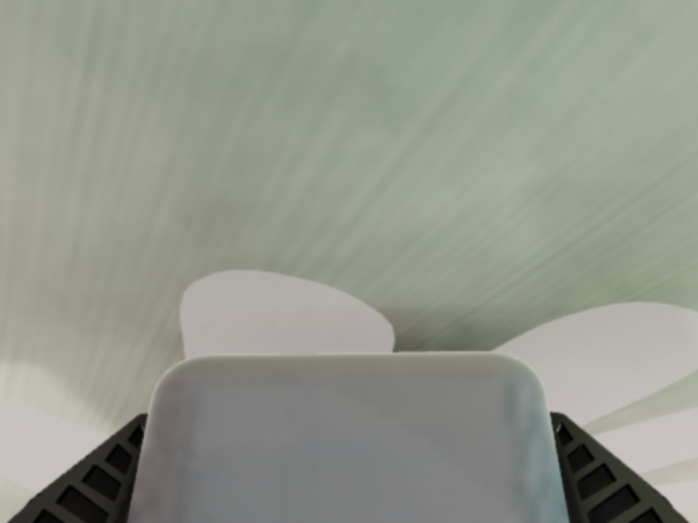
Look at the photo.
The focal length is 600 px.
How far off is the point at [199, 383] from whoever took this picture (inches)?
3.9
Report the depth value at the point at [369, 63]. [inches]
2.8
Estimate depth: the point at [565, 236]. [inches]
3.9
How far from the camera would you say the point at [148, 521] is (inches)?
3.5
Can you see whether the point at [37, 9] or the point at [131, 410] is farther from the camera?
point at [131, 410]
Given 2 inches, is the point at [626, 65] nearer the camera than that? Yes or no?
no
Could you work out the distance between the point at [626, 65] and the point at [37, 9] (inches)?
2.7
